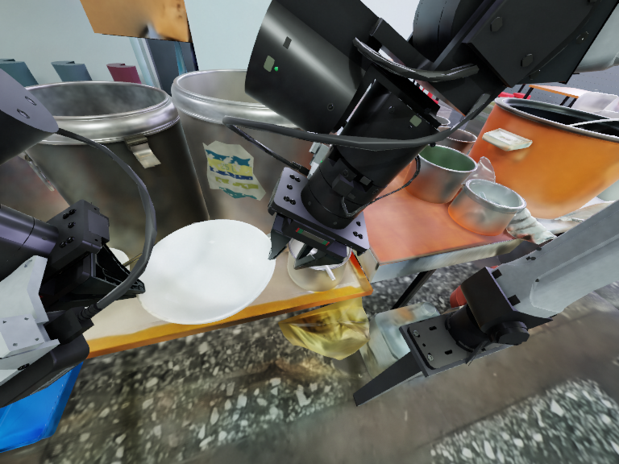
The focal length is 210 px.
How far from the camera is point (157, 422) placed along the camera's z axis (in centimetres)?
79.5

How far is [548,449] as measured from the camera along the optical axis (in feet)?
2.778

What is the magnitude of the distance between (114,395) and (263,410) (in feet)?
1.938

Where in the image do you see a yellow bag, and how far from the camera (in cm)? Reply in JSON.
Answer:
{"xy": [313, 329], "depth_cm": 57.0}

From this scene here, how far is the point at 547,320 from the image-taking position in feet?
0.884

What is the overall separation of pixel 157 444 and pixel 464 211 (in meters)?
1.269

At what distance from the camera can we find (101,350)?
16.62 inches

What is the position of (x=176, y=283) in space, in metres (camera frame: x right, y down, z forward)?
(-0.189, 0.074, 0.302)

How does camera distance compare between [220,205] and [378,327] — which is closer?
[220,205]

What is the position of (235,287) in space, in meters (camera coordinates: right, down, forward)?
(-0.109, 0.083, 0.315)

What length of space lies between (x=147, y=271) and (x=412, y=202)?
2.208 ft

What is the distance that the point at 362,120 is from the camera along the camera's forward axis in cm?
14.3

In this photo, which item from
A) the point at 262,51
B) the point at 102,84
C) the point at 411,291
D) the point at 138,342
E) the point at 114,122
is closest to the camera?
the point at 262,51

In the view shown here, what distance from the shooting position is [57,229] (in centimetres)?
17.8

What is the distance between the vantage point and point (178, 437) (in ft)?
2.538

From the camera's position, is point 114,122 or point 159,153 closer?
point 114,122

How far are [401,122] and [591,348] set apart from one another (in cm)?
193.0

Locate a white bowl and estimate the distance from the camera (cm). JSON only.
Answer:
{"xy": [227, 251], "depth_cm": 35.5}

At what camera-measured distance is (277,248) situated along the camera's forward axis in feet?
0.730
